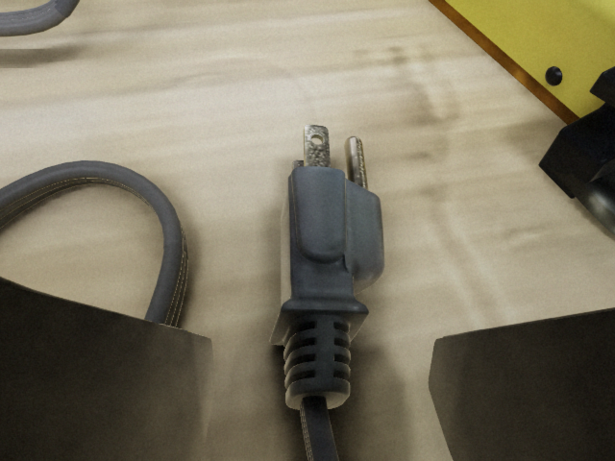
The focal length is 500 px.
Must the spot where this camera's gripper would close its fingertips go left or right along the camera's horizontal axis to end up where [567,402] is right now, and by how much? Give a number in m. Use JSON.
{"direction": "right", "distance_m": 0.023}

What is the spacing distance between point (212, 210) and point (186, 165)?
0.061 feet

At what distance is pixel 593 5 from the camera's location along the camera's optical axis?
0.147 meters

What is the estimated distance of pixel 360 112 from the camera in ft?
0.538

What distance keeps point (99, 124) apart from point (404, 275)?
0.101 meters

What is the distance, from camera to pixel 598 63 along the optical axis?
0.151 m

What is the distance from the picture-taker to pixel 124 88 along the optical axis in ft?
0.532

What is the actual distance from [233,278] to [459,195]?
0.069m

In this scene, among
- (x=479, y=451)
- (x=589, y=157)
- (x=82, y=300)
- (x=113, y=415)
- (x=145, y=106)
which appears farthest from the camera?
(x=145, y=106)

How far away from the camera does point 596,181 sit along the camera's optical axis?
0.142m

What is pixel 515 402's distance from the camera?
0.203ft

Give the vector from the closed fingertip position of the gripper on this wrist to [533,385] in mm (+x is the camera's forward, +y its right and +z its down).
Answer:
(-38, 23, -7)

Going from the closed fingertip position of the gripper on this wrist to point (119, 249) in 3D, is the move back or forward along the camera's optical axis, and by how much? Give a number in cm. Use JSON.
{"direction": "forward", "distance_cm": 3.1}

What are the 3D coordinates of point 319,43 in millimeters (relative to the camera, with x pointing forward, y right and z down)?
(185, 4, -68)

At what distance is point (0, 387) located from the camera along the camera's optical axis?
0.096ft

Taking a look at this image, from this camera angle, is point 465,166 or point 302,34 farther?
point 302,34

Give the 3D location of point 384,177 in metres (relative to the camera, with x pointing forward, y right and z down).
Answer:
(0.148, 0.022, -0.016)

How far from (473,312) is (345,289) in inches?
1.55

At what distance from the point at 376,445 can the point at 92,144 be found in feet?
0.368

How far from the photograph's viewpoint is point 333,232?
106mm

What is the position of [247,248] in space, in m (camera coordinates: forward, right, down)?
(0.129, -0.015, 0.005)

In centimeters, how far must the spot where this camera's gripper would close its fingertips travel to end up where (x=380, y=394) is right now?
2.2

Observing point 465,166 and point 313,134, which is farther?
point 465,166

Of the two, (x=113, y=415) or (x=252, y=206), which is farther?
(x=252, y=206)

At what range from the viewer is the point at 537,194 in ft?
0.487

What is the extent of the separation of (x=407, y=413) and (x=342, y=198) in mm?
48

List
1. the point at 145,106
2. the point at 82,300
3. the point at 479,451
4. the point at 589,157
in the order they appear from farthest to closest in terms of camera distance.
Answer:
1. the point at 145,106
2. the point at 589,157
3. the point at 82,300
4. the point at 479,451
